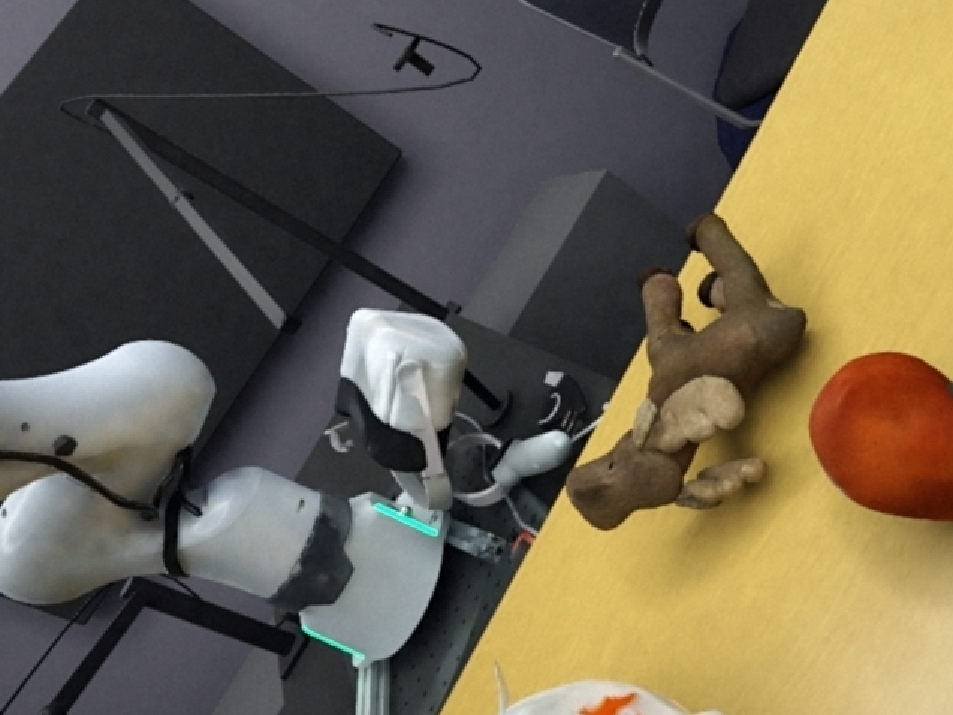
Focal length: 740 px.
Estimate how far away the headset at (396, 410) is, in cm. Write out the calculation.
Physical span ≈ 16.7 cm
Edge pixels: (391, 471), (406, 313)
Span in pixels = sqrt((406 - 391)^2 + (471 - 313)^2) = 159 px
Depth = focal length * physical span / span in pixels = 740 * 16.7 / 159 = 77.7 cm
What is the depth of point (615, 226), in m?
1.91
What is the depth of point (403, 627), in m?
0.77
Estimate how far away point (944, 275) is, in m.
0.44
